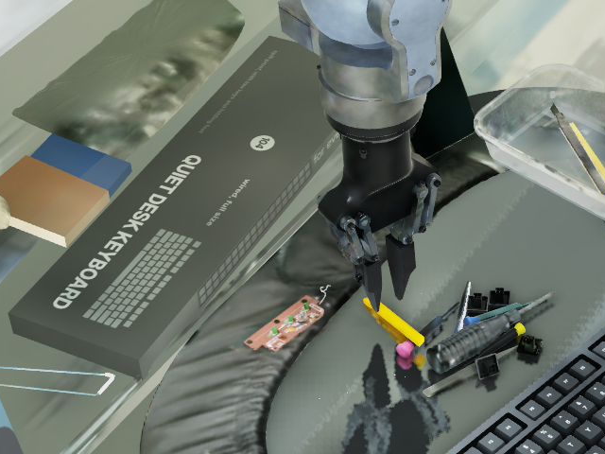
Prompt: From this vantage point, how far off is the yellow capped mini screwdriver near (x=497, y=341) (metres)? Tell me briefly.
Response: About 1.34 meters from the camera.

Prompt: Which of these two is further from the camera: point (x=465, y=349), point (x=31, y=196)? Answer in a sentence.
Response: Point (x=31, y=196), it's more distant.

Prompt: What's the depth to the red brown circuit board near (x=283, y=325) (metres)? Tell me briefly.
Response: Roughly 1.37 meters.

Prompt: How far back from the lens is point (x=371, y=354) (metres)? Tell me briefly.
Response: 1.35 meters, roughly.

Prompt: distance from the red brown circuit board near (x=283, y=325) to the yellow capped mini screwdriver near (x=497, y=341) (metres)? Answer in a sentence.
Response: The distance is about 0.17 meters.

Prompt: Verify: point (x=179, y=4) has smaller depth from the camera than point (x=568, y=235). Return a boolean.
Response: False

